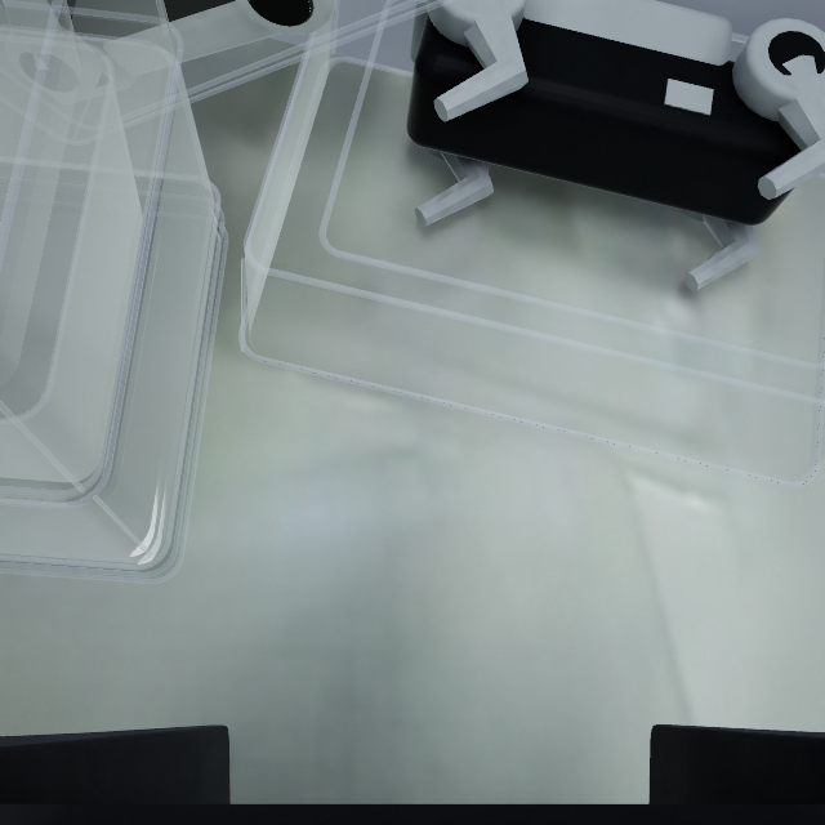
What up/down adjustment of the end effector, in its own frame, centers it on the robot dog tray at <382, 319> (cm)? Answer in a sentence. The gripper's vertical error to the robot dog tray at <382, 319>, expressed in its own frame, is 6.2 centimetres up.
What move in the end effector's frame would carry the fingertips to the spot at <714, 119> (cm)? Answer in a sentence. Using the gripper's own axes, the move from the fingertips to the spot at <714, 119> is 7.3 centimetres right, 11.2 centimetres up and 12.4 centimetres forward.
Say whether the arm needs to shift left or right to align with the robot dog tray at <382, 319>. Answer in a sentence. Measured against the claw, the robot dog tray at <382, 319> lies left.
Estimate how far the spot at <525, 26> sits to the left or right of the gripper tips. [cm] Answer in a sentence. The TCP must translate sideways to align with the spot at <525, 26>, by 2.5 centimetres right.
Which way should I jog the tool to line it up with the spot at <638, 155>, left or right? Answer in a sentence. Aligning the TCP with the spot at <638, 155> requires a shift to the right.
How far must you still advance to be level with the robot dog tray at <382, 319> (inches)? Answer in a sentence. The fingertips would come level with the robot dog tray at <382, 319> after a forward move of 4.2 inches.
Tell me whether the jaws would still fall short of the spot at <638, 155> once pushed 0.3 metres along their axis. No.
